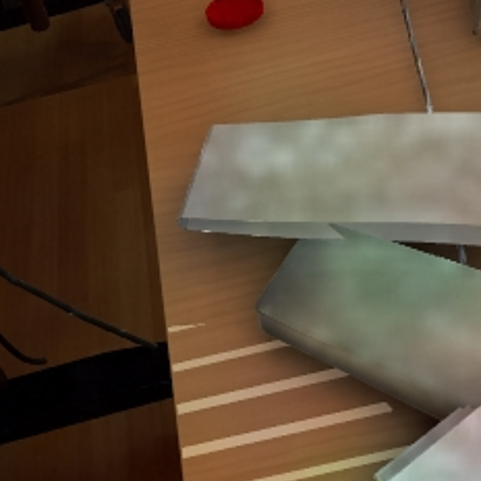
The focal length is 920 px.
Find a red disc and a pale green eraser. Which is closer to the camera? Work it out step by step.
Red disc: at (231, 5), depth ≈ 51.1 cm
Pale green eraser: at (426, 357), depth ≈ 30.2 cm
Depths: 30.2 < 51.1
Answer: pale green eraser
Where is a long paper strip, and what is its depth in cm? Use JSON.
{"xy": [428, 171], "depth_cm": 34.9}
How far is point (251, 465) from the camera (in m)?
0.305
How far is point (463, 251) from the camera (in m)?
0.349
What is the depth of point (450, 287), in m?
0.321
